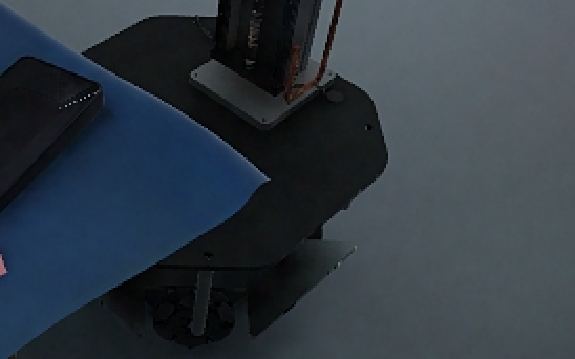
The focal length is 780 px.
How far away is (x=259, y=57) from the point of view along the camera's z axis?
1.28 m

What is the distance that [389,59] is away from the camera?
199.8 centimetres

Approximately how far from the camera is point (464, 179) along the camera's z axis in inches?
68.51

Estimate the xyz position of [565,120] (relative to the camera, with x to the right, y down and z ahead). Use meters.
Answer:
(0.621, -0.131, 1.931)

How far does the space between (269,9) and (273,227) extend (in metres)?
0.34

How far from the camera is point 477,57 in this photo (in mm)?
2056

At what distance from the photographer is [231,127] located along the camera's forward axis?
124.9 centimetres

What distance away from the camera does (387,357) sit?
1.39 meters

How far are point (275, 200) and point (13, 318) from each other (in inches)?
28.67

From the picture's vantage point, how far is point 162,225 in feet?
1.69

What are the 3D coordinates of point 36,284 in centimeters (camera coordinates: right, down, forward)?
(-15.3, 6.4, 46.1)

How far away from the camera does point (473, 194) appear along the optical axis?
1.71 m

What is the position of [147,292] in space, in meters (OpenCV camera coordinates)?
(-0.247, 0.201, 1.363)

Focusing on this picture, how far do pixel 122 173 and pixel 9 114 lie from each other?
9.5 cm

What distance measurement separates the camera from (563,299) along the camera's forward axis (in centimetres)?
155.4
